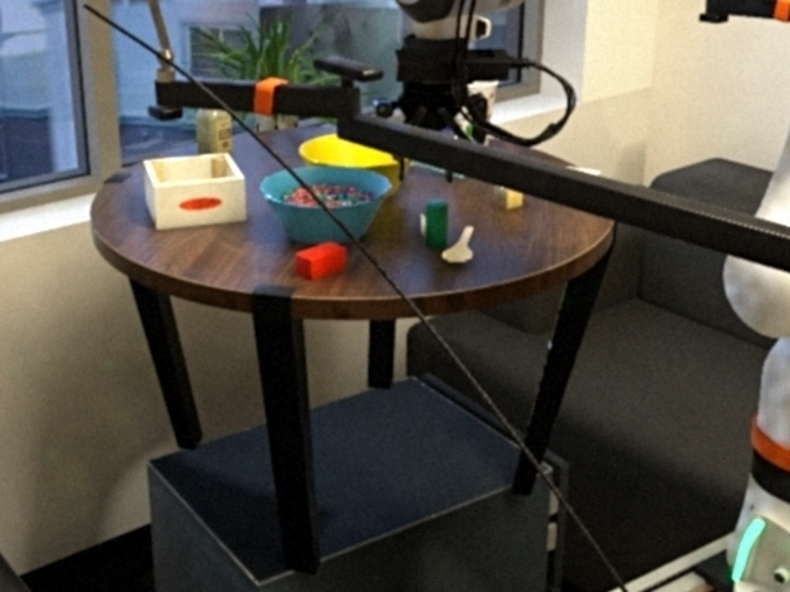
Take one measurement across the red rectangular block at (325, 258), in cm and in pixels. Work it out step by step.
True size ≈ 6.7 cm
Endpoints: (296, 270), (345, 252)
Size in the image = sqrt((345 - 296)^2 + (270 - 252)^2) = 52 px
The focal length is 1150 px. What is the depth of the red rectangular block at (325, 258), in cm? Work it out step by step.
Depth = focal length * true size / size in the image = 1150 * 6.7 / 52 = 148.2 cm
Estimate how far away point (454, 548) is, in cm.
178.6
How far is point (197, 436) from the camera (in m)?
1.952
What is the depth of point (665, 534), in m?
2.018
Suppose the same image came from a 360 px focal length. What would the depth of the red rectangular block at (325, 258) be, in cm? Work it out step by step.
Depth = focal length * true size / size in the image = 360 * 6.7 / 52 = 46.4 cm
